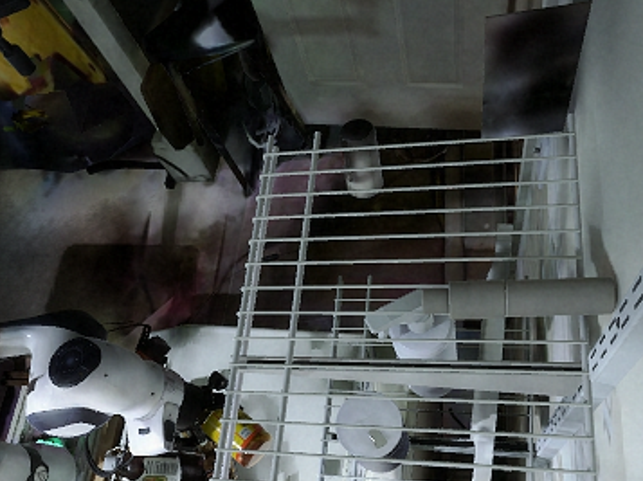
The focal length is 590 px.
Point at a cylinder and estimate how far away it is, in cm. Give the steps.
Location: (588, 294)
Endpoints: (421, 301), (615, 294)
Span in the image = sqrt((615 - 421)^2 + (301 - 294)^2) = 194 px
True span ≈ 14.6 cm
Depth = focal length * true span / span in the image = 590 * 14.6 / 194 = 44.4 cm
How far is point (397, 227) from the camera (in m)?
2.37
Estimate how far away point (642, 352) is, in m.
0.38
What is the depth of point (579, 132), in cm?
61.6
